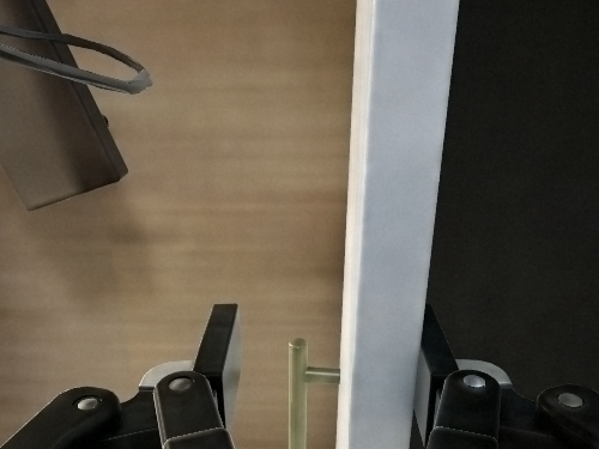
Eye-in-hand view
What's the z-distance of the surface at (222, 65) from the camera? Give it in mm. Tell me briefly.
About 497 millimeters from the camera.

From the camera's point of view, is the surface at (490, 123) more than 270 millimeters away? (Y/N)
Y.

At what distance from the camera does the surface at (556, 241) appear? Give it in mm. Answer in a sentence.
I'd estimate 387 millimeters.

